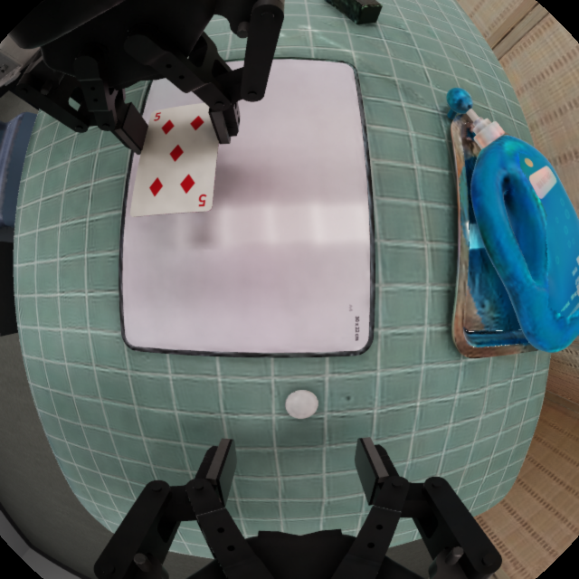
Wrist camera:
Prompt: Find which of the spot at pixel column 143, row 526 and the blue detergent bottle seen at column 522, row 184 lies farther from the camera.
Response: the blue detergent bottle seen at column 522, row 184

Prompt: Of the playing card seen at column 177, row 137 and the spot at pixel column 124, row 218, which one is farther from the camera?
Response: the spot at pixel column 124, row 218

Prompt: Work out whether the spot at pixel column 162, row 147 or the spot at pixel column 67, row 244 is the more distant one.
Response: the spot at pixel column 67, row 244

Prompt: How far away does the round white disc seen at column 298, row 400 sit from the point where this was shot? Report lengths in inches. Roughly is fine. Say it as you would aloud.
Response: eight inches

Prompt: Estimate, in the real 3D scene, the distance from the spot at pixel column 389, row 89 to the spot at pixel column 67, row 244. Report lengths in inches. Roughly is fine. Say it as you would aloud.
Response: fifteen inches

Prompt: Please report the distance between the lens and the spot at pixel column 449, row 238. Report lengths in inches. Roughly is fine. Say it as you would aloud.
Response: eight inches

Prompt: So how far away from us is the spot at pixel column 116, row 324 in this picture? Report lengths in inches. Roughly is fine. Say it as you would aloud.
Response: eight inches

Prompt: Give me the range from the camera to the spot at pixel column 389, row 89. Report lengths in inches. Roughly is fine. Say it as you would aloud.
Response: eight inches

